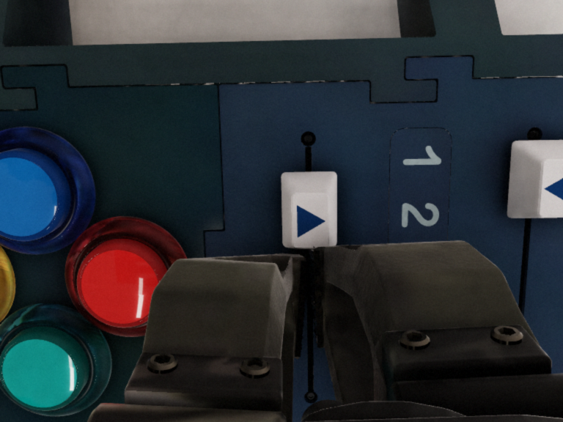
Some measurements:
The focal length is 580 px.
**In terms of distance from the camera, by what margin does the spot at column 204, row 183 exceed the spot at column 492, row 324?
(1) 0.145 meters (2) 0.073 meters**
2

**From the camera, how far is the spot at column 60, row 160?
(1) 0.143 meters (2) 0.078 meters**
1

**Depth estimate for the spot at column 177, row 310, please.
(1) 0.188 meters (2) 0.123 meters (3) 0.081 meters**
3

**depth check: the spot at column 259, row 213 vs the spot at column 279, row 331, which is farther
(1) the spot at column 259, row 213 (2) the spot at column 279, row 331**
1

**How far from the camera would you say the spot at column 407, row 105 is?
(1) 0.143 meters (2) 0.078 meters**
1

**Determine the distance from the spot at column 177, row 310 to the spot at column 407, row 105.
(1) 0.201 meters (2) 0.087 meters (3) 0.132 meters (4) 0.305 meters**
2

